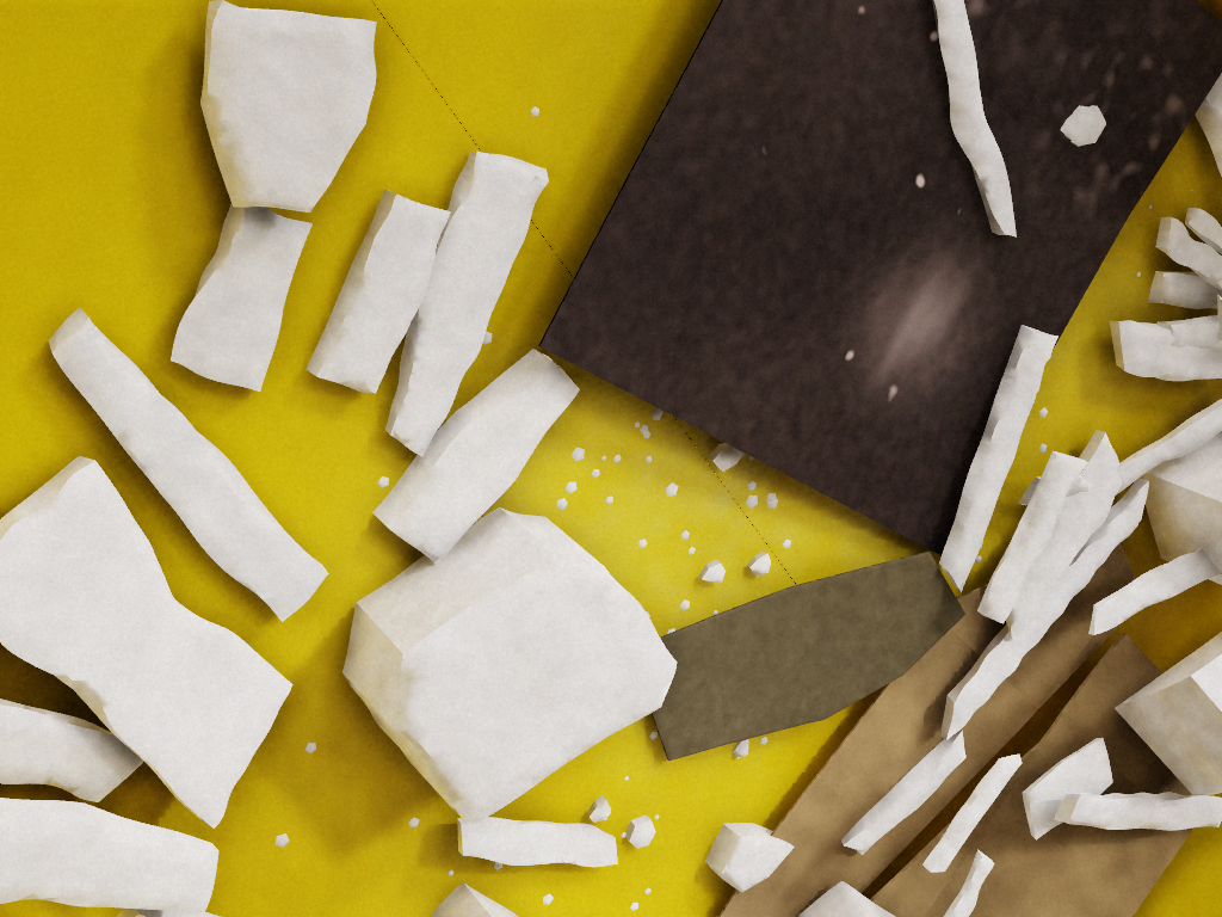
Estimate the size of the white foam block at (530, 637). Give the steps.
Physical size ≈ 3.9 cm
Opposite edges: (386, 733), (616, 582)
Apparent size = √((616 − 386)² + (733 − 582)²) = 275 px
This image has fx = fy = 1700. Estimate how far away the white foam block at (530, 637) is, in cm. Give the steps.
Distance = focal length × physical size / apparent size = 1700 × 3.9 / 275 = 24.1 cm
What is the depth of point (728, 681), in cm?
28.3
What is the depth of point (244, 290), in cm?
22.1
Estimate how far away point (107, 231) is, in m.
0.215
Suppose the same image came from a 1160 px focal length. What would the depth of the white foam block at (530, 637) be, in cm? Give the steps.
Distance = focal length × physical size / apparent size = 1160 × 3.9 / 275 = 16.5 cm
